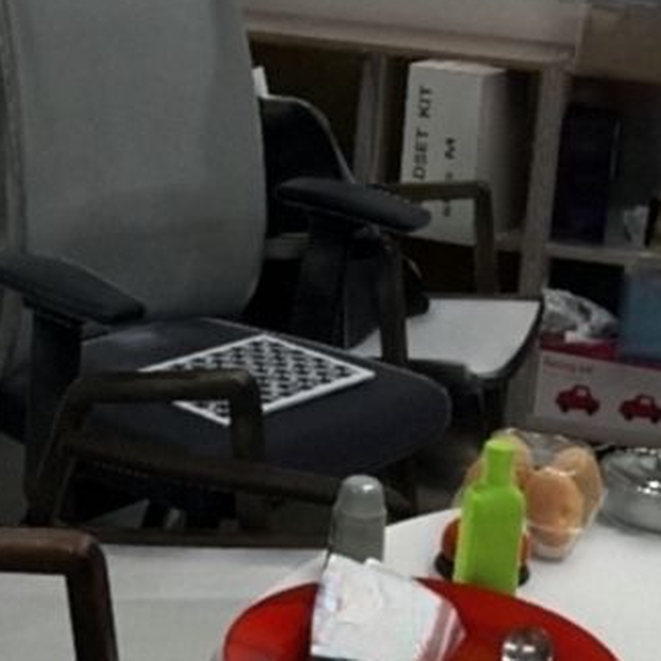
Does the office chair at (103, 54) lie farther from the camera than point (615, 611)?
yes
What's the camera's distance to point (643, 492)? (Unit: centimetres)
144 cm
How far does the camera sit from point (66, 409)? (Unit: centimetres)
213 cm
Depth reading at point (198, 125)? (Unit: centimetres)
259 cm
